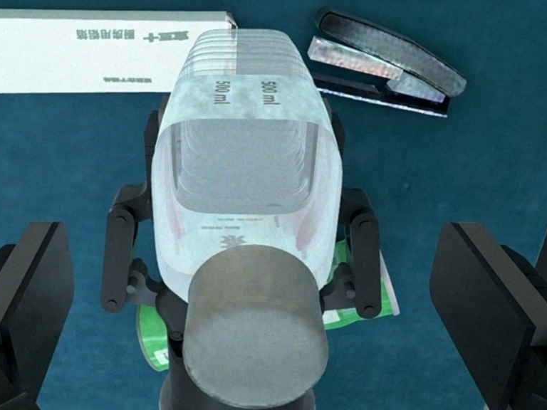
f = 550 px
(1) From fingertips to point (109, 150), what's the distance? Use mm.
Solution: Looks like 318 mm.
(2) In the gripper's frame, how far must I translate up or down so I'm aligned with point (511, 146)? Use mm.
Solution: Move the gripper 91 mm down.
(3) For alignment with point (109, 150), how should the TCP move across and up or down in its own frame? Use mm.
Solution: Move 94 mm left and 99 mm down.
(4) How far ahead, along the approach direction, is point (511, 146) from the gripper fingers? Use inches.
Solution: Around 10.9 in to go.
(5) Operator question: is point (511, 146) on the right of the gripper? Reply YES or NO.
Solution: YES
